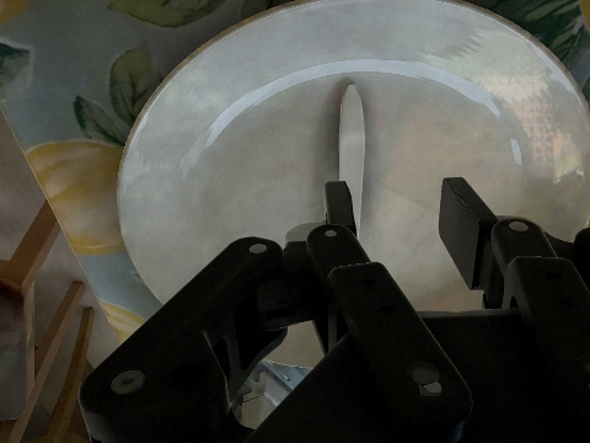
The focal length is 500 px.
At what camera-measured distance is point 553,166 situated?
0.223m

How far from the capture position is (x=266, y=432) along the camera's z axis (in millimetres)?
75

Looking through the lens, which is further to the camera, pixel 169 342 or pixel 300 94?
pixel 300 94

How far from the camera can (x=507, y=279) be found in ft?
0.354

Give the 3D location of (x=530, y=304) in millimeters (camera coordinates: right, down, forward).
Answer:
(43, 15, 90)

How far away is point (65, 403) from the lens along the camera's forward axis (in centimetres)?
123.1

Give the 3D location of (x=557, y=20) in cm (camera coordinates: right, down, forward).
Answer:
(10.7, -8.2, 20.1)

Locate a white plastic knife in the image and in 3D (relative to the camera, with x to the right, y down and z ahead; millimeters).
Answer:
(354, 166), at (27, -25, 225)

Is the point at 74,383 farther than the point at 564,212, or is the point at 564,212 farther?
the point at 74,383

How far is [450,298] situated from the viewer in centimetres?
28.5

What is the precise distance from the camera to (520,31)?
175 mm

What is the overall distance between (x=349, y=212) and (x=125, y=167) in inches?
4.41

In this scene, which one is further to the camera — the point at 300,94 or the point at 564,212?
the point at 564,212

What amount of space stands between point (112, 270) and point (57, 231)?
72.4cm

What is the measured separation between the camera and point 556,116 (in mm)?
202

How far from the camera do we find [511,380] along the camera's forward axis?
0.081m

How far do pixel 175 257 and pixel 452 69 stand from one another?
0.520ft

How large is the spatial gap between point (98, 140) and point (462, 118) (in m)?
0.166
